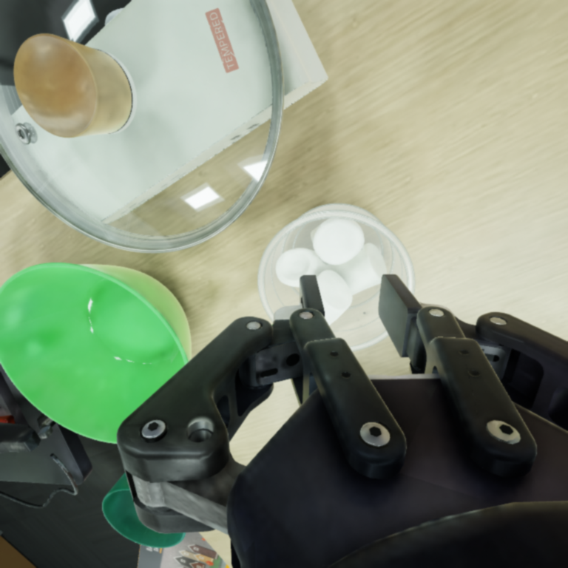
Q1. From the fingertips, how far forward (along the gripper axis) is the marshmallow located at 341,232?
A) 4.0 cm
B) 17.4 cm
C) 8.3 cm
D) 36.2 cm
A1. A

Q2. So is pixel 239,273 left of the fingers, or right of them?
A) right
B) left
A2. B

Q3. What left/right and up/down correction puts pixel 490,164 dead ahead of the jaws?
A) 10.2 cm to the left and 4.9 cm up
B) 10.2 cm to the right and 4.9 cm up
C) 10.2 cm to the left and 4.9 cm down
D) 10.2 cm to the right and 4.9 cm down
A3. B

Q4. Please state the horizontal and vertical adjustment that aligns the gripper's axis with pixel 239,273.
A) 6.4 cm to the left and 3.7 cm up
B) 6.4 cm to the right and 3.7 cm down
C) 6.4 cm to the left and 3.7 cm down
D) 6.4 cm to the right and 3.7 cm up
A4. C

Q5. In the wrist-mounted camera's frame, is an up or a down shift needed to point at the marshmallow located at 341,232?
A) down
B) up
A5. B

